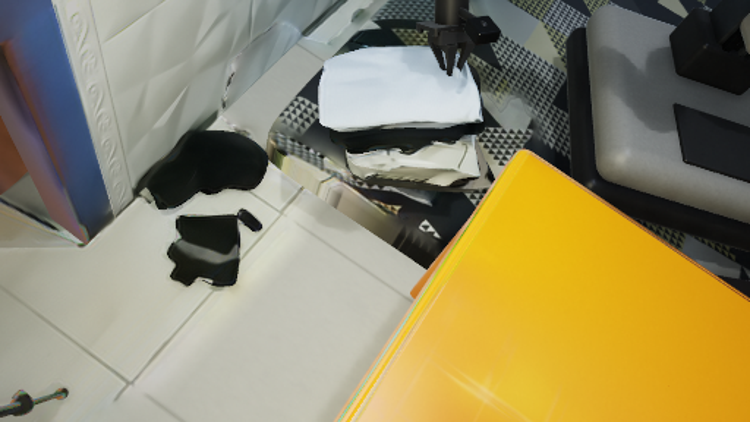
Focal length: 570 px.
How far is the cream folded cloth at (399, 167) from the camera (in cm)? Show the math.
True size ≈ 22.0 cm
Edge pixels: (353, 174), (477, 157)
Size in the image = √((477 - 353)² + (174 - 157)²) = 125 px
Distance = focal length · true size / size in the image = 570 · 22.0 / 125 = 100.3 cm
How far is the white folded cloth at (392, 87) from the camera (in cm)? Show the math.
True size ≈ 27.0 cm
Edge pixels: (317, 90), (477, 85)
Size in the image = √((477 - 317)² + (90 - 85)²) = 160 px
Distance = focal length · true size / size in the image = 570 · 27.0 / 160 = 96.2 cm
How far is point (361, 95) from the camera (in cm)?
95.5
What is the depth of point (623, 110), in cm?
108.5
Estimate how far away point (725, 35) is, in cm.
110.8
